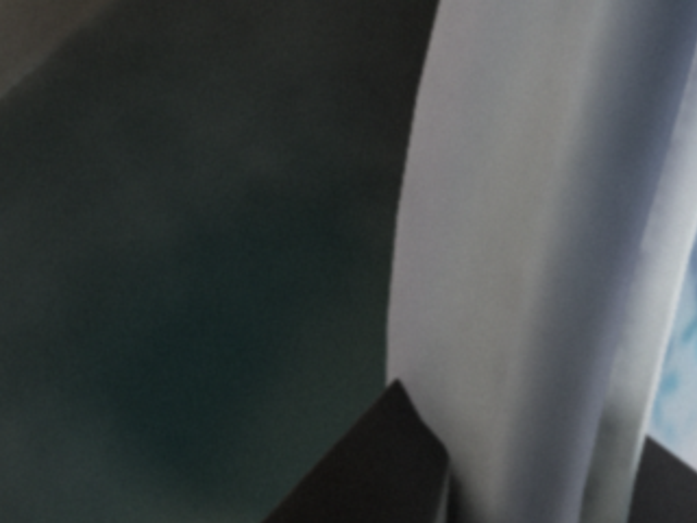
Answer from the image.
[request] What is the true 3D distance from pixel 340,3 to pixel 166,260 (cm)? Number only.
[reply] 7.2
[request] What is the true 3D distance from pixel 682,5 to pixel 216,397 (cm)? Number only.
[reply] 27.5
[request] What is the true 3D distance from pixel 55,297 to pixel 68,388 (cm)? Number only.
[reply] 2.3
[request] Depth order question: does pixel 123,478 come after pixel 682,5 going away from the camera? (yes/no)
[reply] Yes.
[request] distance camera pixel 166,260
[cm] Number only.
[reply] 31.1
[request] distance camera pixel 68,388
[cm] Number only.
[reply] 30.7
[request] If I'm looking through this camera, how far away is pixel 340,3 (cm)? Number only.
[reply] 31.7
